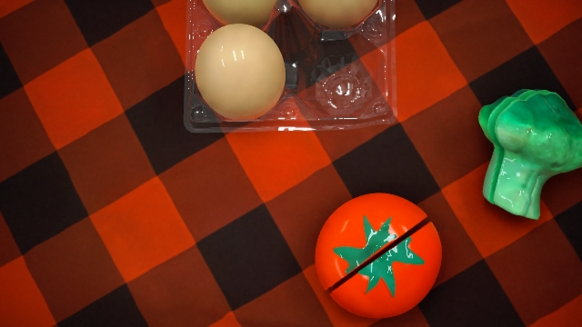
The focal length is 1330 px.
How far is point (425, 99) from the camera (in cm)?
68.4
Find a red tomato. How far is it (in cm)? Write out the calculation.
Position in the image: (406, 279)
Opposite edges: (352, 313), (441, 249)
Apparent size = sqrt((441 - 352)**2 + (313 - 249)**2) = 110 px
Actual size ~ 5.2 cm
Distance = focal length * actual size / apparent size = 1330 * 5.2 / 110 = 62.9 cm
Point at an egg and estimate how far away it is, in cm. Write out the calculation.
Position in the image: (249, 57)
Opposite edges: (194, 71), (285, 71)
Apparent size = 285 - 194 = 91 px
Actual size ~ 4.4 cm
Distance = focal length * actual size / apparent size = 1330 * 4.4 / 91 = 64.3 cm
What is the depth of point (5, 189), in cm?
69.2
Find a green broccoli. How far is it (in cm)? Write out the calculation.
Position in the image: (538, 135)
Opposite edges: (536, 219), (539, 92)
Apparent size = sqrt((539 - 536)**2 + (219 - 92)**2) = 127 px
Actual size ~ 6.2 cm
Distance = focal length * actual size / apparent size = 1330 * 6.2 / 127 = 64.9 cm
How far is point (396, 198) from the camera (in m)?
0.633
